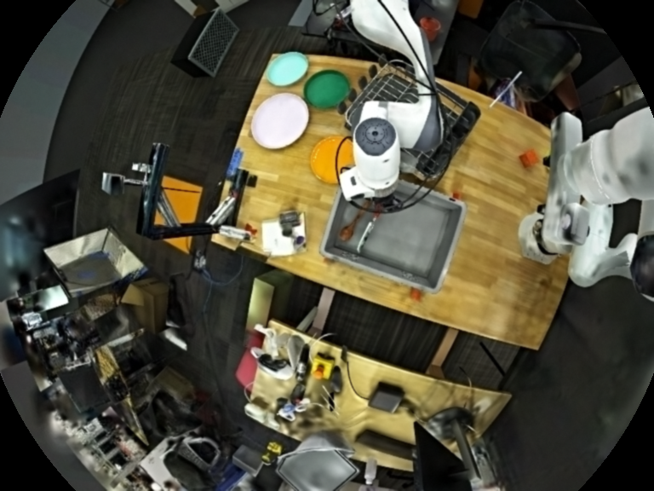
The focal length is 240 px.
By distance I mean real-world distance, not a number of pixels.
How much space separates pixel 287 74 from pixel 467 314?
1.199 m

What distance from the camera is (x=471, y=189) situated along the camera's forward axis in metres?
0.732

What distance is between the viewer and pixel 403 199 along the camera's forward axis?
0.787m

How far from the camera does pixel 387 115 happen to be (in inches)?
15.77

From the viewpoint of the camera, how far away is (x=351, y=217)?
0.833 meters

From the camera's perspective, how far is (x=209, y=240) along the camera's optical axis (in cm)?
181.8

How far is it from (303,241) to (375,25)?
0.695 m

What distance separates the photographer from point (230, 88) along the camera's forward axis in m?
1.676

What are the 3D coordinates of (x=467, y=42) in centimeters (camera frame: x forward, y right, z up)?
(121.1, 111.9, 162.3)

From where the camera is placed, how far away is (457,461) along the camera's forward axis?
0.671 metres

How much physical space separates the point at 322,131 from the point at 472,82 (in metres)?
1.321

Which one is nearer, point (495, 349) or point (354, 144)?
point (354, 144)

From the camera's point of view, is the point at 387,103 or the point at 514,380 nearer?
the point at 387,103

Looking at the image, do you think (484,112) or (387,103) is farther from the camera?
(484,112)

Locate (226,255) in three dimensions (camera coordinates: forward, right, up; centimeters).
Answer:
(179.0, -79.4, -7.7)

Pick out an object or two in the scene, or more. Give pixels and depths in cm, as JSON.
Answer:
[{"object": "green plate", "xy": [321, 94], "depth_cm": 81.5}, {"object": "light blue plate", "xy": [282, 76], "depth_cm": 84.1}, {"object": "pale plate", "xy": [274, 128], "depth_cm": 86.7}, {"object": "white paper", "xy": [278, 236], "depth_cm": 89.7}]

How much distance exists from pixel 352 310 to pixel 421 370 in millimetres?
710

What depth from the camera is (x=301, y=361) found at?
0.894 m
